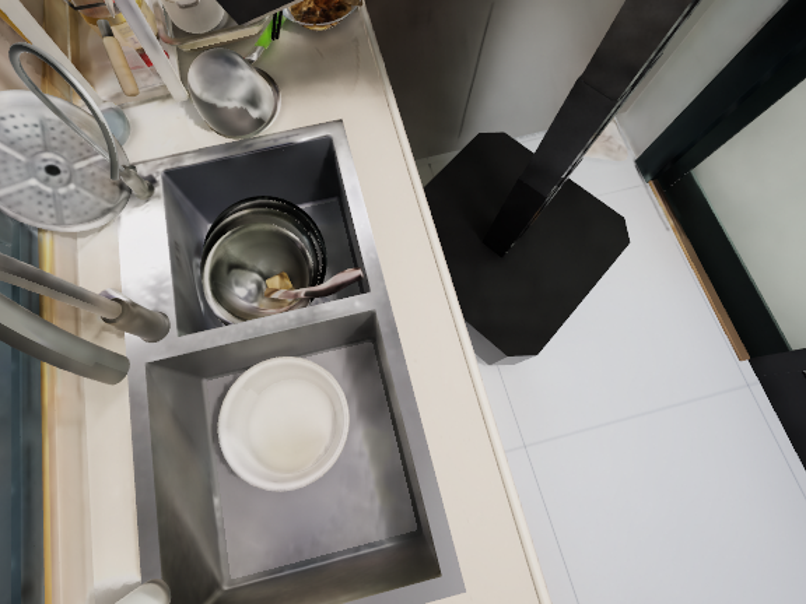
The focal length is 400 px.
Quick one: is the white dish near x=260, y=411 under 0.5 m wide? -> Yes.
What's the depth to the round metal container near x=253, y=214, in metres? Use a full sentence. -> The camera's distance to the round metal container near x=253, y=214 comes out to 0.748 m.
